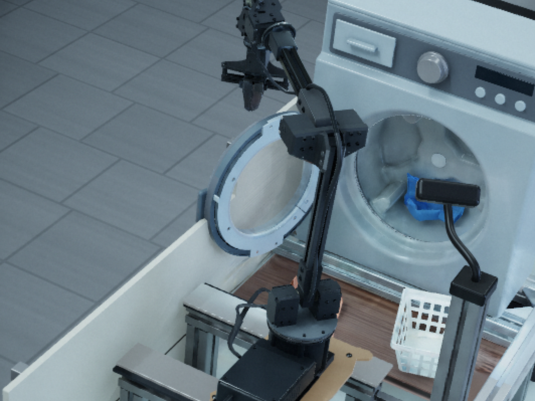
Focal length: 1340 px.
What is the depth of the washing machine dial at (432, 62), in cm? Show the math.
Physical size ~ 4.7 cm
Opposite edges: (432, 51), (432, 83)
Size in pixels = 83 - 51 = 32 px
Distance from the camera = focal length * physical size / size in pixels = 1340 * 4.7 / 32 = 196.8 cm
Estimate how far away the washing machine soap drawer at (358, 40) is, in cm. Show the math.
Physical size ~ 10.0 cm
Opposite edges: (335, 33), (394, 53)
Size in pixels = sqrt((394 - 335)**2 + (53 - 33)**2) = 62 px
Distance from the camera = focal length * physical size / size in pixels = 1340 * 10.0 / 62 = 216.1 cm
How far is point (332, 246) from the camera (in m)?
2.230
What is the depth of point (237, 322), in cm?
192.5
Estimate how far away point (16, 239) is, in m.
3.674
